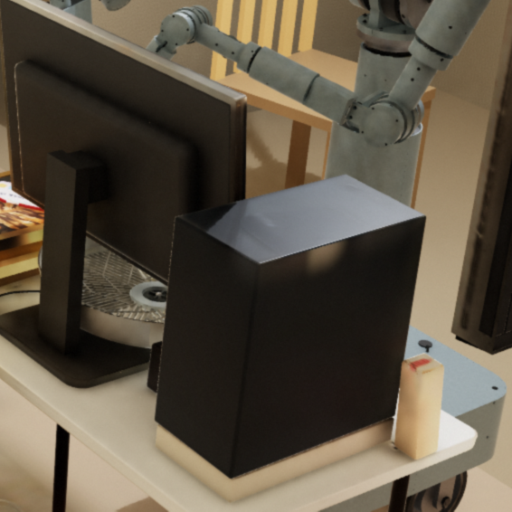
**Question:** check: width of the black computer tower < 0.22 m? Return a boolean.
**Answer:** False

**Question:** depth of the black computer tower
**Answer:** About 2.01 m from the camera.

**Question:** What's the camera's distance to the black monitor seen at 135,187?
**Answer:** About 2.23 m.

